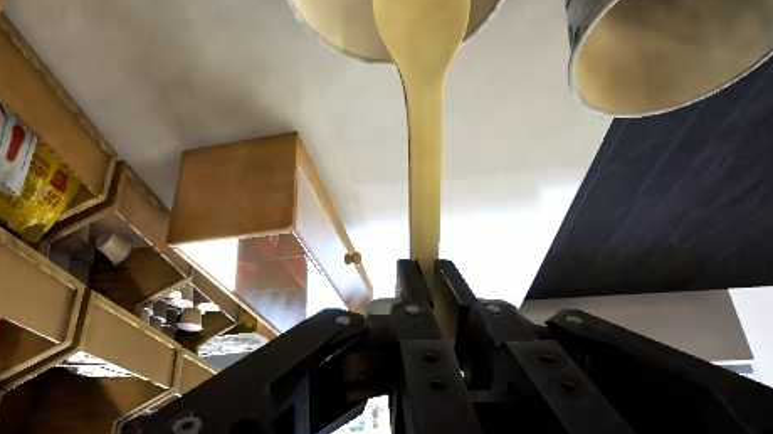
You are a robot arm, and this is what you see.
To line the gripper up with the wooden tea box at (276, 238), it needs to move 7.9 cm left.
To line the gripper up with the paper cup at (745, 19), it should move 15.5 cm right and 9.2 cm up.
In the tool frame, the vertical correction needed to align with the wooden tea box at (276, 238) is 5.4 cm down.
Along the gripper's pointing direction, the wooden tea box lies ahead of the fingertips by 21.4 cm.
